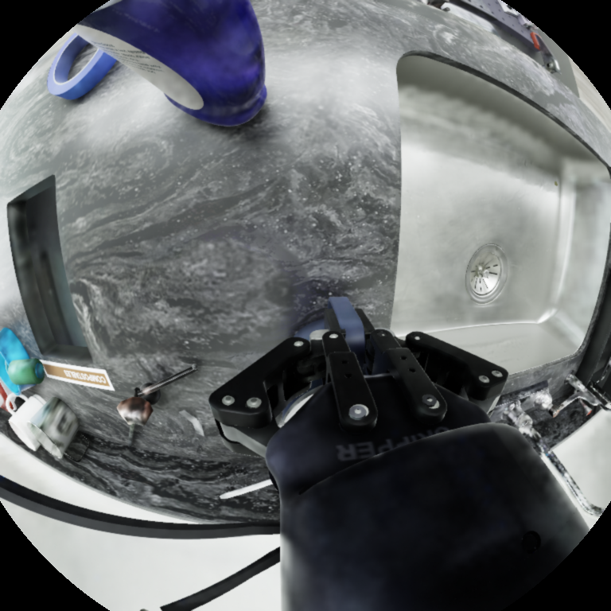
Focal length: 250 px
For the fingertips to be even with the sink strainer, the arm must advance 8.5 inches.
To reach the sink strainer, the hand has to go right.
